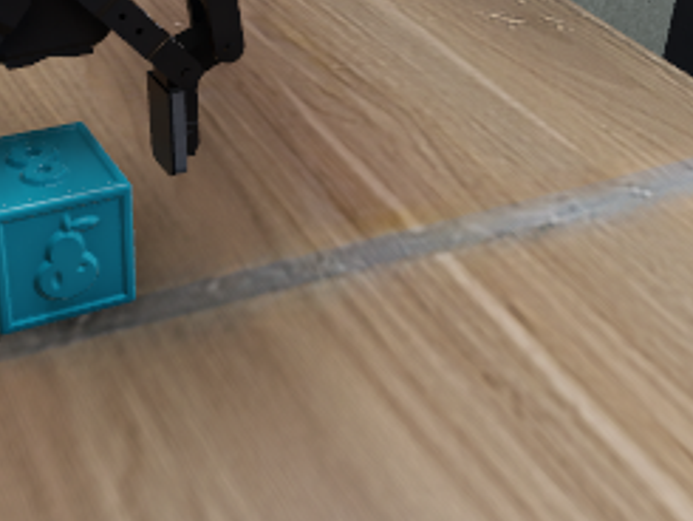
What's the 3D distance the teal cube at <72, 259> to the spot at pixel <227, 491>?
Measured point to point, the teal cube at <72, 259> and the spot at pixel <227, 491> are 11.1 centimetres apart.
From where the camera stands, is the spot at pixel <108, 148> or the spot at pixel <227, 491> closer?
Between the spot at pixel <108, 148> and the spot at pixel <227, 491>, the one that comes first in depth is the spot at pixel <227, 491>.
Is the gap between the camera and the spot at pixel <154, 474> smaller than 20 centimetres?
no
